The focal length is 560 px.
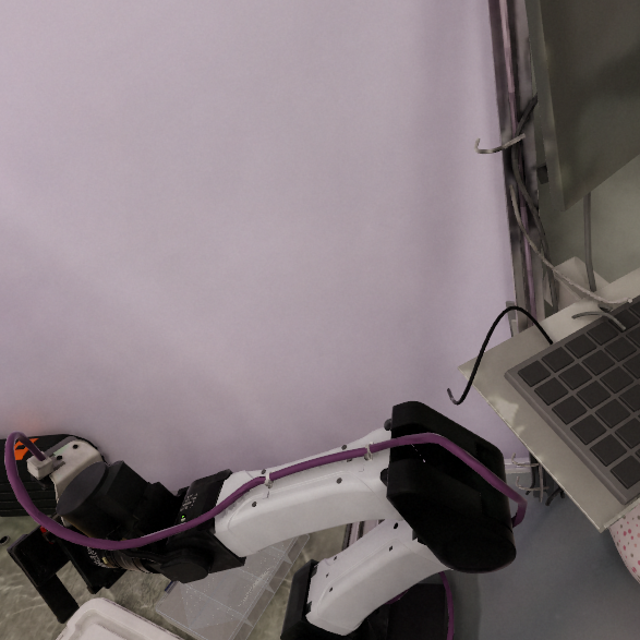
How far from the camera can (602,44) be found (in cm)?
37.0

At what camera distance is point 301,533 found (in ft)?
1.618

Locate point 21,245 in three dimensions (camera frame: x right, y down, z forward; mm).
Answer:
(-391, -102, 782)

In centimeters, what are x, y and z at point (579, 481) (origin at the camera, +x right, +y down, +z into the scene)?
(20.8, 12.6, 42.6)

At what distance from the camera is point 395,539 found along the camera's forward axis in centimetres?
49.7

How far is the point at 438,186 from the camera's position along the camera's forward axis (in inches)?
24.34

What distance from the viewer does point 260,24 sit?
1.809 ft

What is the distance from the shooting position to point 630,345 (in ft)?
1.605

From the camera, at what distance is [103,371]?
0.912 meters

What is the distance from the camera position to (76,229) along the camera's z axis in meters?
0.749

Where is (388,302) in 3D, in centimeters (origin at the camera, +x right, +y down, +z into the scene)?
(9.7, -2.5, 72.9)

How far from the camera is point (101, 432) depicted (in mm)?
1013
